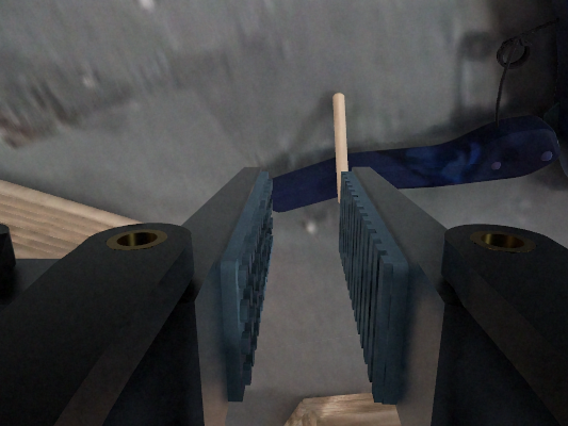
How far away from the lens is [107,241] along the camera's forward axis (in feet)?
0.141

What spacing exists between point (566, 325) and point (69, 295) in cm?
3.5

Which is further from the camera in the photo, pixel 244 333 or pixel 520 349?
pixel 244 333

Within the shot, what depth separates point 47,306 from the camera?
1.20 inches

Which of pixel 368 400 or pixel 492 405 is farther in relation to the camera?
pixel 368 400

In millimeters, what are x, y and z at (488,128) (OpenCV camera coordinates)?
(84, -35, 170)

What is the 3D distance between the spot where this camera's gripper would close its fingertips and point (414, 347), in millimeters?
63

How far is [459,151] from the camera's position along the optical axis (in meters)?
0.169

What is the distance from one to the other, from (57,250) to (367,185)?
182 mm

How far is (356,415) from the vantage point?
0.315 m

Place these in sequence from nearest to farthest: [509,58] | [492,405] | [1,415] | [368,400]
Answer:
[1,415] → [492,405] → [509,58] → [368,400]

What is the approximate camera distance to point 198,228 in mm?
63

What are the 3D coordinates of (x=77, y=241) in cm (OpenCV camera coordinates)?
(-10.2, 1.4, 20.8)

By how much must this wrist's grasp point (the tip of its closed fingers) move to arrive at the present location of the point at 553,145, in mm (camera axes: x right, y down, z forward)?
(101, -27, 55)

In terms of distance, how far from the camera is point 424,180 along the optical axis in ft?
0.571

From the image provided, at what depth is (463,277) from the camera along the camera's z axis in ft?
0.125

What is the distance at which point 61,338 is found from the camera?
0.027 meters

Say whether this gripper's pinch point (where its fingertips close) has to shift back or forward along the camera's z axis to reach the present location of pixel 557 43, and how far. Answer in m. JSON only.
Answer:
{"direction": "forward", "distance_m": 0.043}

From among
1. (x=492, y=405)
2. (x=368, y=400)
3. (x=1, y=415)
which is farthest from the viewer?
(x=368, y=400)

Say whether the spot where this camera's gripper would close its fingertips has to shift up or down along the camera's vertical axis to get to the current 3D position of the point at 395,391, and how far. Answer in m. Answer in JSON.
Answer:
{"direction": "down", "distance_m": 0.025}

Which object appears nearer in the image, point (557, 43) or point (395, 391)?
point (395, 391)

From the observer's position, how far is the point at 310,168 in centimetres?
18.4

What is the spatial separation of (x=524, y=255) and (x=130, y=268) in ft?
0.117

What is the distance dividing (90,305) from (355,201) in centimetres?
5.9

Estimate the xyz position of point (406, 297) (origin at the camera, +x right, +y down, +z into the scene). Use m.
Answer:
(0.016, 0.011, 0.053)

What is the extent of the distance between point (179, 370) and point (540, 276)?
34 mm

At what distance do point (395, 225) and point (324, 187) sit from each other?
0.114 meters
